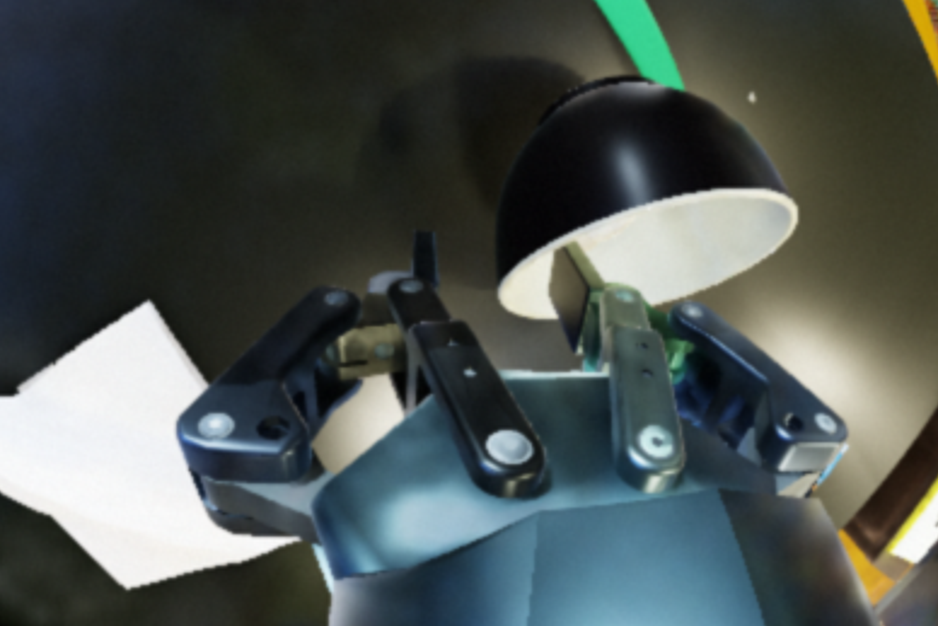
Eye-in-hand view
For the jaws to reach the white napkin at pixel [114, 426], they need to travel 7.1 inches to the left, 4.1 inches down and 0.3 inches forward.
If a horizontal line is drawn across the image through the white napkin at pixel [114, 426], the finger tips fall above it.
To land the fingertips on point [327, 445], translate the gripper 2.8 inches to the left, 4.8 inches down and 1.0 inches forward.
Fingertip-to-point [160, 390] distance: 6.7 inches.
